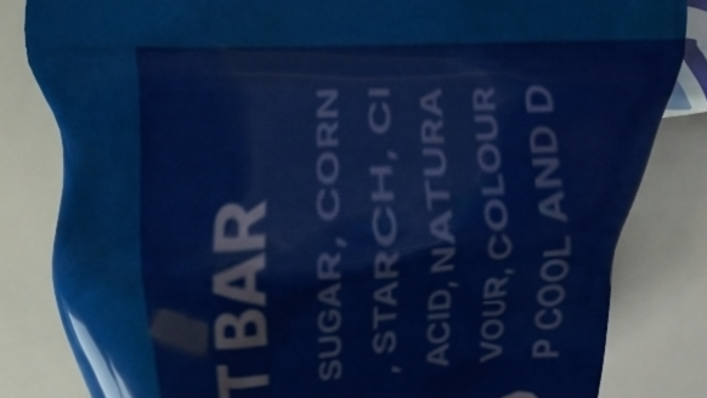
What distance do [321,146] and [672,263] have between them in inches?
9.49

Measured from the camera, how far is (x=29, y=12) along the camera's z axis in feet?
0.24

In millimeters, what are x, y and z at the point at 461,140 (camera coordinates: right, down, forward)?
(8, -4, 71)

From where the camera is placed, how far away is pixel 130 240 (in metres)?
0.07

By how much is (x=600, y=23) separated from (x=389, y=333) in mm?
29

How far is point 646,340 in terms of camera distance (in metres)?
0.30

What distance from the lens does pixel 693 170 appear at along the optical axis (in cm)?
27.2

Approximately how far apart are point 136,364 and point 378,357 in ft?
0.06

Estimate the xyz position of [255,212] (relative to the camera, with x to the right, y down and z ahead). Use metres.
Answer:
(-0.007, 0.001, 0.067)

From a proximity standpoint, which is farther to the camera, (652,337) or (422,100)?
(652,337)

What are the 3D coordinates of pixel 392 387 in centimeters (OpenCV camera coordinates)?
(0.3, 1.4, 7.0)

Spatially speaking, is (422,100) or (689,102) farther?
(689,102)

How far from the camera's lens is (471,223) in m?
0.07

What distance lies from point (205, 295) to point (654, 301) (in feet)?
0.84

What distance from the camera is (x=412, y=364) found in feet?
0.23

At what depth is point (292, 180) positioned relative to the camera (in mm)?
69

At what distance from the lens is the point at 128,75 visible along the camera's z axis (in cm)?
7.3

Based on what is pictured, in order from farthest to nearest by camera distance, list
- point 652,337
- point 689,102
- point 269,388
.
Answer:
point 652,337 → point 689,102 → point 269,388

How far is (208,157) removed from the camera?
0.07 m

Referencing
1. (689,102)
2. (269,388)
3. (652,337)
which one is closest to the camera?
(269,388)
